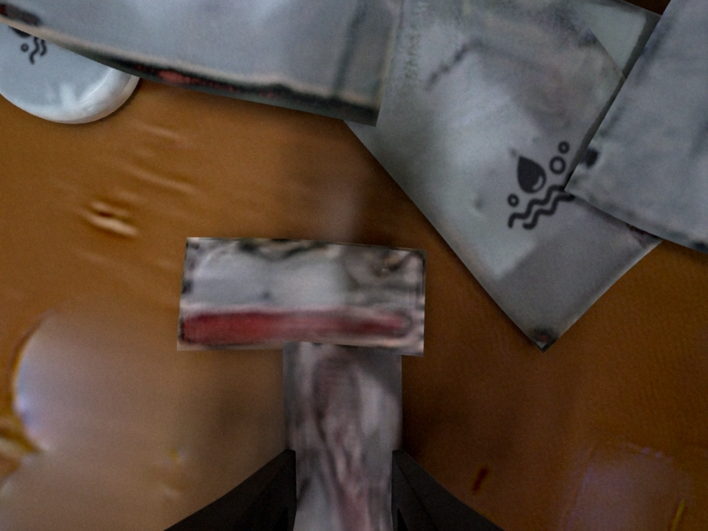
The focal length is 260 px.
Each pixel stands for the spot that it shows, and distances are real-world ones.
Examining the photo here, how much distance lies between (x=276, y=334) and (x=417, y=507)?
0.162ft

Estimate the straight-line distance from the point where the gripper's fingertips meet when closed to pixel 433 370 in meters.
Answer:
0.04

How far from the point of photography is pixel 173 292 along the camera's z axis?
79 mm

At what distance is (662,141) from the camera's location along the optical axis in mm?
70

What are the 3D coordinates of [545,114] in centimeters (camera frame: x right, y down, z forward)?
(5.6, -4.4, 7.5)

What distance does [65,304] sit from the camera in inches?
3.09

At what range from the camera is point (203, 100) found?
7.9cm

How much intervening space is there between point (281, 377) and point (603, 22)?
14.1 cm

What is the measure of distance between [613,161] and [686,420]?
0.275ft

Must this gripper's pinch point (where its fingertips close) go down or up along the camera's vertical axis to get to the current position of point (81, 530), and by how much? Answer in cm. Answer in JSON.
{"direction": "down", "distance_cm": 1.9}

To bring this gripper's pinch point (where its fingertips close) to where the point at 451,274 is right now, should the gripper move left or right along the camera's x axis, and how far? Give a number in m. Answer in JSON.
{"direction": "right", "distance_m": 0.033}

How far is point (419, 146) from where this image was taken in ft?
0.23

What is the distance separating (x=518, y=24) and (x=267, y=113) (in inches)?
2.92

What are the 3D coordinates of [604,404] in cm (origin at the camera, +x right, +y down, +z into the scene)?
(7.8, 4.3, 8.0)

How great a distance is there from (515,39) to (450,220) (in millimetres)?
51

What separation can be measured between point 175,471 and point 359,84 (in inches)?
4.96

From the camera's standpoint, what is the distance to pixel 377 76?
0.227 ft

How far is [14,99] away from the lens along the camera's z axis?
71 mm

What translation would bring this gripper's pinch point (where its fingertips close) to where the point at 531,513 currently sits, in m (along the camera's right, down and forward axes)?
(0.058, 0.015, 0.000)

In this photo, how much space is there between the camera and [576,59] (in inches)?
2.79

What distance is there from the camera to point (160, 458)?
0.08 metres

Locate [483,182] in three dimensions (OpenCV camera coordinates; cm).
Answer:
(3.7, -2.4, 7.4)
